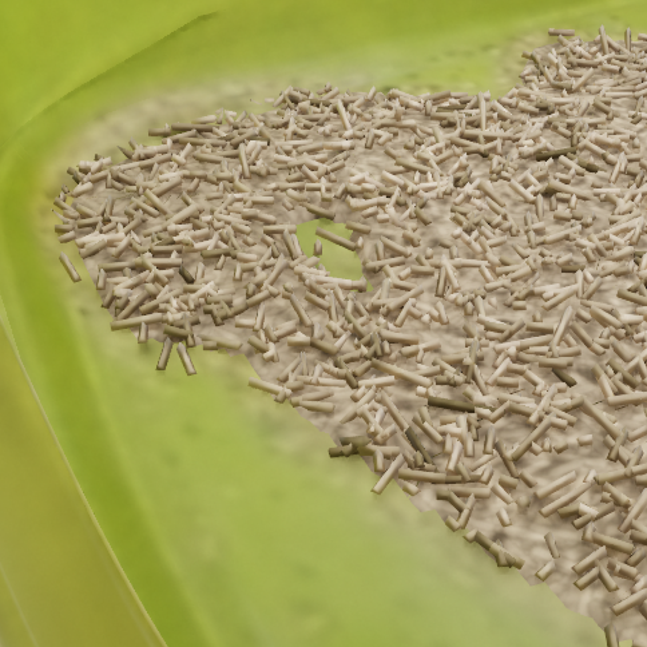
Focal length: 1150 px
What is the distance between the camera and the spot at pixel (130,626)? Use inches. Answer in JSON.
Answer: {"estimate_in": 3.6}
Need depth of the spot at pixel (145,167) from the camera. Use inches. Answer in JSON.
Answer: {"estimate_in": 10.9}
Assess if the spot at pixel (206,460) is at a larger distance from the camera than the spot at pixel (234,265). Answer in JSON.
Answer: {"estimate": false}
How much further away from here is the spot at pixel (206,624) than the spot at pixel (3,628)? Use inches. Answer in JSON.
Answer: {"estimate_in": 3.5}
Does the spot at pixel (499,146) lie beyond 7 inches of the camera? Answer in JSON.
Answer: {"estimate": true}
